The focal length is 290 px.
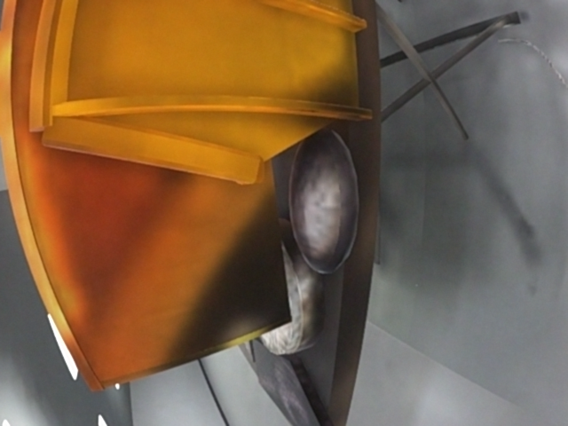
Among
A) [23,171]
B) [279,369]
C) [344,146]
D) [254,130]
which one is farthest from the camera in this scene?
[279,369]

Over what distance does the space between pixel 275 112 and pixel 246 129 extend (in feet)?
0.05

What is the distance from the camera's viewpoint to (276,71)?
0.12 meters

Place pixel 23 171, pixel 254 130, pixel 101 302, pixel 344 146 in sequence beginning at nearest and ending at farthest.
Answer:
pixel 23 171 → pixel 101 302 → pixel 254 130 → pixel 344 146

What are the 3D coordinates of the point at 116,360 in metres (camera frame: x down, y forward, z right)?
(0.063, 0.097, -0.071)

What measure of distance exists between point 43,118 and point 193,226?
0.07 m

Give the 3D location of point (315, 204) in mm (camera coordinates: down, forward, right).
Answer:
(-4, 152, 17)

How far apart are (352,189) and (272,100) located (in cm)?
6.2

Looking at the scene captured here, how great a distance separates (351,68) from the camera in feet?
0.48

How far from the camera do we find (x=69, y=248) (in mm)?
85

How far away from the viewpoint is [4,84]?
0.06 m

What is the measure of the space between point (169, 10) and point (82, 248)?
0.321 ft

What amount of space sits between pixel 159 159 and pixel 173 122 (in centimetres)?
1.6

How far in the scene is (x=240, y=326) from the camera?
0.14 m

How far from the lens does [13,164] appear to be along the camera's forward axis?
2.71 inches

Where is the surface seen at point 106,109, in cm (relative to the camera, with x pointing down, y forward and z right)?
(-3.5, 8.0, -6.0)

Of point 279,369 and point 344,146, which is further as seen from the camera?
point 279,369

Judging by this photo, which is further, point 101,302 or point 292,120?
point 292,120

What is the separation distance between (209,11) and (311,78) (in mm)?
59

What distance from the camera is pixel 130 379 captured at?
101 mm

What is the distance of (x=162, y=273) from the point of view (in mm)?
109

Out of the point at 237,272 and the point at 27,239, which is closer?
the point at 27,239

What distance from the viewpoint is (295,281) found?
0.20m
